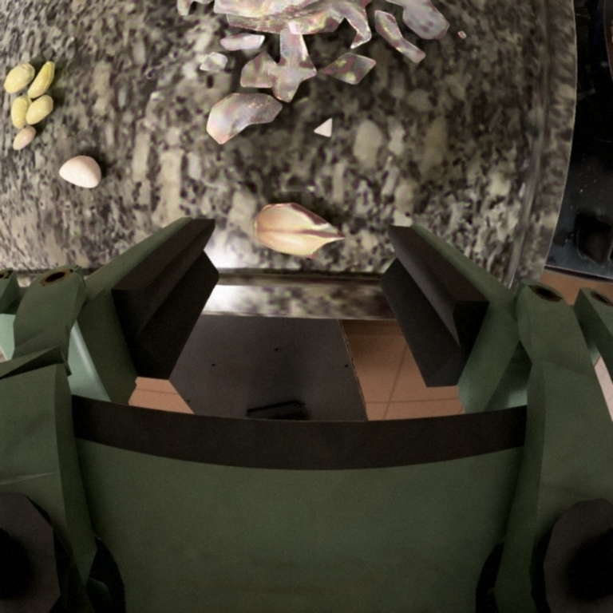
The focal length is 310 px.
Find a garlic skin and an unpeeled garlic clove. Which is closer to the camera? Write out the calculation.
Garlic skin: pixel (416, 10), depth ≈ 7.9 cm
Unpeeled garlic clove: pixel (300, 234), depth ≈ 11.8 cm
Depths: 7.9 < 11.8
Answer: garlic skin
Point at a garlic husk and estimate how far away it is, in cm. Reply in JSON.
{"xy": [383, 28], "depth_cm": 8.5}
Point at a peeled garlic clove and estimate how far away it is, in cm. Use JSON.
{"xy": [17, 114], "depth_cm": 8.1}
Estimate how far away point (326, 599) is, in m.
0.01
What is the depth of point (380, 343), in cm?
122.6
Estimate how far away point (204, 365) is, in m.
0.80
